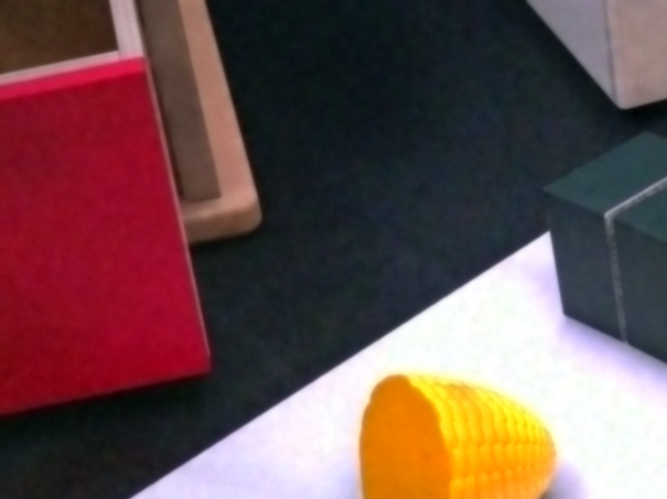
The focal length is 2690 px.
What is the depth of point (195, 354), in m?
0.660
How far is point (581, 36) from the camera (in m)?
0.773
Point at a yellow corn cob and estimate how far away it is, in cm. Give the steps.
Location: (474, 442)
Edge pixels: (360, 466), (555, 466)
Span in the image = 555 - 360 = 195 px
Physical span ~ 4.4 cm
Depth = focal length * physical span / span in the image = 2690 * 4.4 / 195 = 60.7 cm
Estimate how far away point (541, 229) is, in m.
0.724
